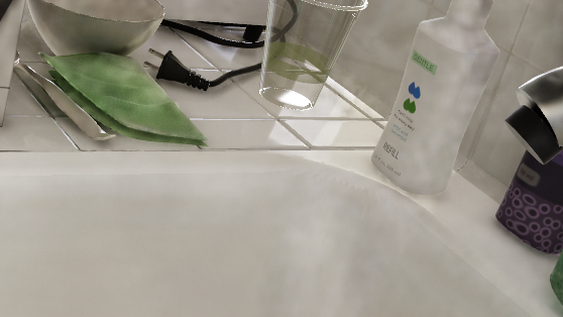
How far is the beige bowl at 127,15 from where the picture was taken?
105.2 cm
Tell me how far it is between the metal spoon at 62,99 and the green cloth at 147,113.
7.1 cm
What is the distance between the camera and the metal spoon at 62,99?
89.4 cm
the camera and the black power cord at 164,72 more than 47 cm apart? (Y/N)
Y
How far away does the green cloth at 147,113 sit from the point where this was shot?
91.7 cm
